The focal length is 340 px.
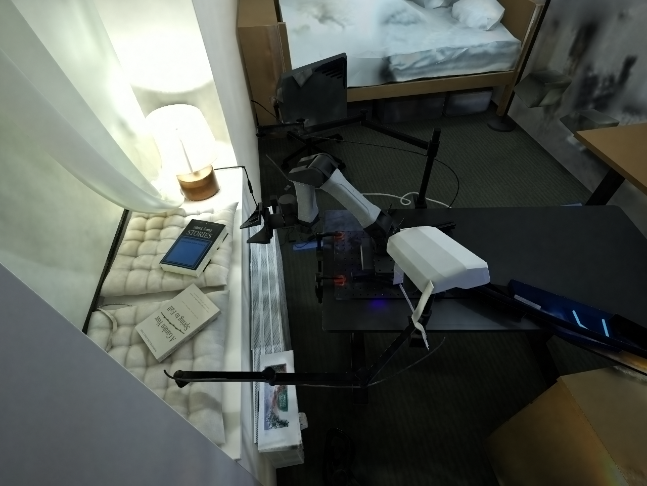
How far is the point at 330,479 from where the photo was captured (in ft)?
4.671

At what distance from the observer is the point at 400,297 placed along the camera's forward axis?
44.09 inches

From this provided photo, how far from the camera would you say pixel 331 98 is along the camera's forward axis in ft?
8.244

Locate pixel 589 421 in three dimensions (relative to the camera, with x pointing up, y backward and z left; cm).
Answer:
(-45.7, -87.4, -68.2)

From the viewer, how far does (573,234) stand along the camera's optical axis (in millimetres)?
1287

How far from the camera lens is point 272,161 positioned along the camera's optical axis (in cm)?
296.8

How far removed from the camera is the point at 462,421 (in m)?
1.552

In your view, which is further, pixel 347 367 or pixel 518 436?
pixel 347 367

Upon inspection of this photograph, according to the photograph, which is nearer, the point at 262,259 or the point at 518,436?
the point at 518,436

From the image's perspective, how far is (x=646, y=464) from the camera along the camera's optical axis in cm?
80.8

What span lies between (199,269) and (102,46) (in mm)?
697

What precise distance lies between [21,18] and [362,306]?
102.0cm

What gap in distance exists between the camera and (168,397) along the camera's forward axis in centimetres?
88.6

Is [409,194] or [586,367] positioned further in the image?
[409,194]

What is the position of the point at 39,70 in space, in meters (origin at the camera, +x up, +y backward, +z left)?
(0.319, -0.629, 0.525)

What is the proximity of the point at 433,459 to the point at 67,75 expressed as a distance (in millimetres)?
1884

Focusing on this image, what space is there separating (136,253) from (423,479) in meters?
1.455
